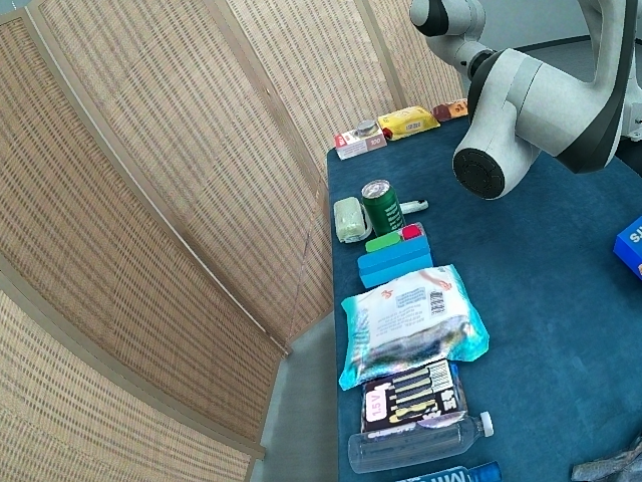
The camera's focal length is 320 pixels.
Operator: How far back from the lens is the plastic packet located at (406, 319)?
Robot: about 41.5 cm
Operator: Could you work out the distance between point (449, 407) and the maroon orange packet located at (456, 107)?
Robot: about 83.8 cm
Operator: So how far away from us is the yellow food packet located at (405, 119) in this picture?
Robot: about 88.2 cm
